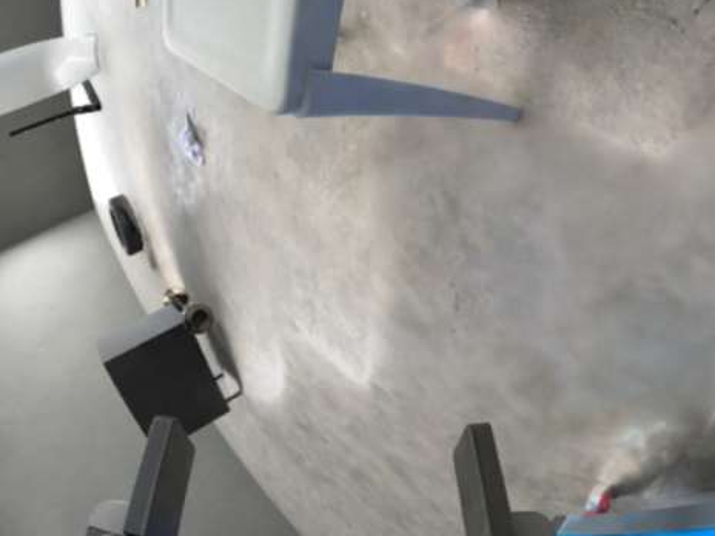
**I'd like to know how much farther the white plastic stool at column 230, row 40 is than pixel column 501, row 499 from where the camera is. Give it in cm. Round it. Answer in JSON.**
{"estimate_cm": 28}

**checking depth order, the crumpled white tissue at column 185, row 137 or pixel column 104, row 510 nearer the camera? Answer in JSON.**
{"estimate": "pixel column 104, row 510"}

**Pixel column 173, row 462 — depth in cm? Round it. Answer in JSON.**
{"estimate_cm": 10}

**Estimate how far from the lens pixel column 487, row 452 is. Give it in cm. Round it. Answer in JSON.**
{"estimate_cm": 10}

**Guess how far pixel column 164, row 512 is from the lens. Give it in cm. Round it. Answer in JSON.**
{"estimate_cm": 8}

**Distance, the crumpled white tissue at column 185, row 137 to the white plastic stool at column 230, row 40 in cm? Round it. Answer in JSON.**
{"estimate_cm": 136}

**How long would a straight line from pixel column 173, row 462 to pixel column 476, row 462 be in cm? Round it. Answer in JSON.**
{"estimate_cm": 8}

